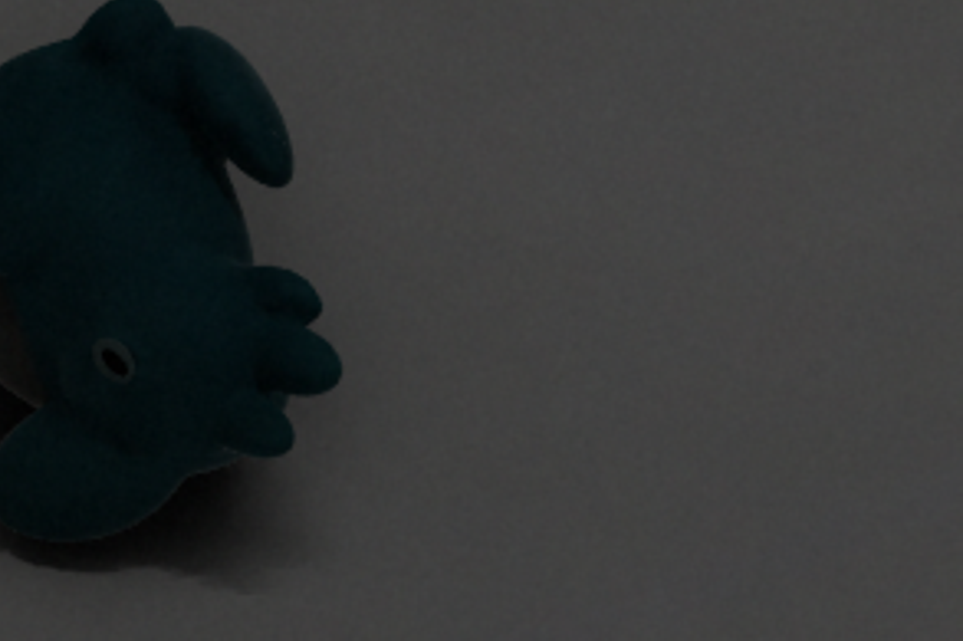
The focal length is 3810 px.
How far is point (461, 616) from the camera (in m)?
0.562
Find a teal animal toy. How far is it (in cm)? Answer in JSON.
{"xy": [119, 297], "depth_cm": 55.4}
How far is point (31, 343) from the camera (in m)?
0.565
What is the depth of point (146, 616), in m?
0.560
